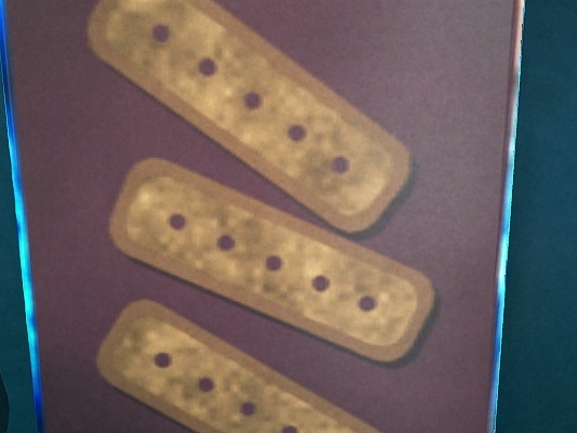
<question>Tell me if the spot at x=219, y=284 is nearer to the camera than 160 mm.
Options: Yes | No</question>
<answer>Yes</answer>
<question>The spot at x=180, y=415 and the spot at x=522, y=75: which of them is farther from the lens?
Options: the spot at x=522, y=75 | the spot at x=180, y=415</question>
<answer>the spot at x=522, y=75</answer>
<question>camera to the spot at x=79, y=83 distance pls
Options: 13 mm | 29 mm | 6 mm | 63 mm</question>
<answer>63 mm</answer>
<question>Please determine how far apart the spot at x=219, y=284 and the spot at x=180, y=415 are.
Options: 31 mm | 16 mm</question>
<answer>16 mm</answer>
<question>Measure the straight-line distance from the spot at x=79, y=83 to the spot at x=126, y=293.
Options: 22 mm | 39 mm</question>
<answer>22 mm</answer>
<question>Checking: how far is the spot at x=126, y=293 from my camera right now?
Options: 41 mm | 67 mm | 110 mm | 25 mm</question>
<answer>67 mm</answer>
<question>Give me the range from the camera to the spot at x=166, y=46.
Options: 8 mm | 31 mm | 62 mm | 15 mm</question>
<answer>62 mm</answer>
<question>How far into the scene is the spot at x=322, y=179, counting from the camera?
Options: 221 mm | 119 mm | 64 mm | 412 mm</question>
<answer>64 mm</answer>
